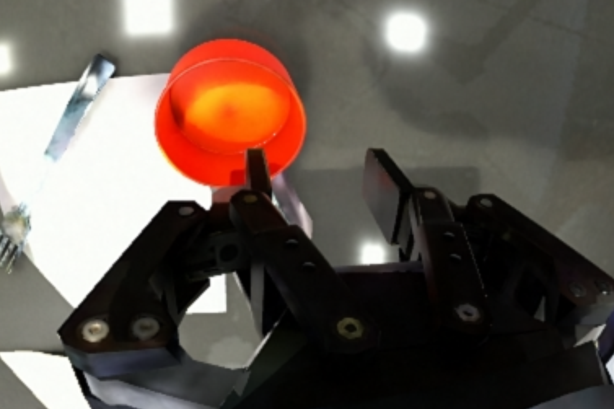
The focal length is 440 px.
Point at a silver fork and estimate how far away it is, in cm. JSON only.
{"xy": [92, 87], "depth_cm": 23.0}
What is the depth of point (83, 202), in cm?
27.5
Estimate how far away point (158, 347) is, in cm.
7.6
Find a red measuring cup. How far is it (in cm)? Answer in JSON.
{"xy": [264, 113], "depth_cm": 23.9}
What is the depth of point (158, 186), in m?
0.267
